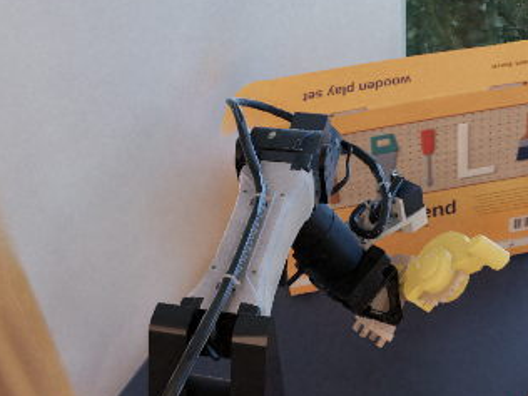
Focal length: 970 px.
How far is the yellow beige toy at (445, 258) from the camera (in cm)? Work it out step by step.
Physical size ≈ 6.8 cm
Edges: (436, 237), (461, 294)
Size in pixels = √((461 − 436)² + (294 − 237)²) = 62 px
Depth = focal length × physical size / size in pixels = 970 × 6.8 / 62 = 106.4 cm
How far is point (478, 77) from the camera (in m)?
1.111
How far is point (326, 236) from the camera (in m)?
0.945
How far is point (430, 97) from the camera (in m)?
1.118
